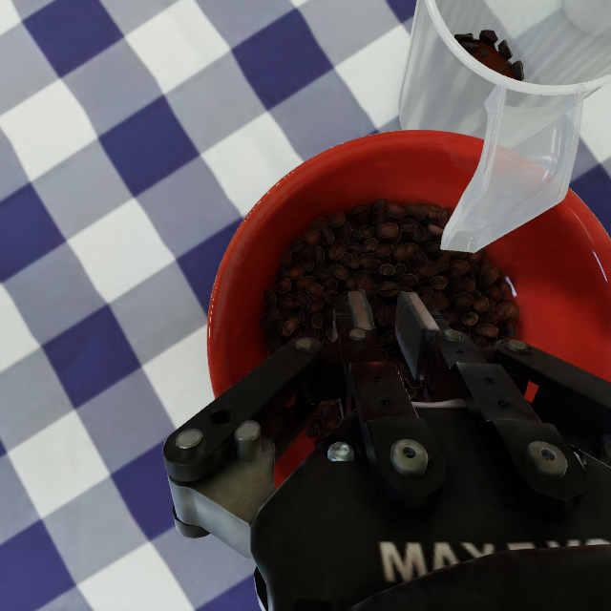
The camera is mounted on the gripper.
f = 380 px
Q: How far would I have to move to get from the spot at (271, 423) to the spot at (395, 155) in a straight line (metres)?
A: 0.114m
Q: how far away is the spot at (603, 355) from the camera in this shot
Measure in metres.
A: 0.149m
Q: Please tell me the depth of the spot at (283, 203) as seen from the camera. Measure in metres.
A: 0.153m
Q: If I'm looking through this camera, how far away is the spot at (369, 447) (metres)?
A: 0.078m
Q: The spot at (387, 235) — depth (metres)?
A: 0.179m
